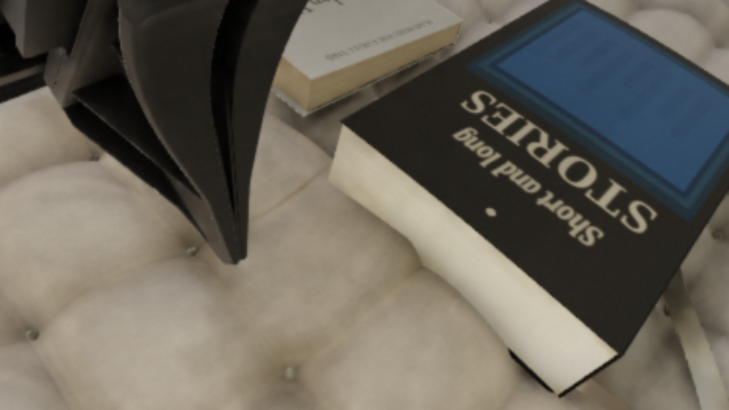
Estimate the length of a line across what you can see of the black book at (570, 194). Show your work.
Real size ≈ 13.8 cm
Endpoints: (400, 86), (680, 264)
Size in pixels = √((680 - 400)² + (264 - 86)²) = 332 px
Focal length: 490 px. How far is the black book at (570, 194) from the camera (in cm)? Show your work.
Depth = focal length × real size / size in pixels = 490 × 13.8 / 332 = 20.4 cm
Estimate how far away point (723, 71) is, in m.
0.365
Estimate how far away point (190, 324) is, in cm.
19.8
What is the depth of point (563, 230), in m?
0.193
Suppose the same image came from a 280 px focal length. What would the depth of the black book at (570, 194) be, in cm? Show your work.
Depth = focal length × real size / size in pixels = 280 × 13.8 / 332 = 11.6 cm
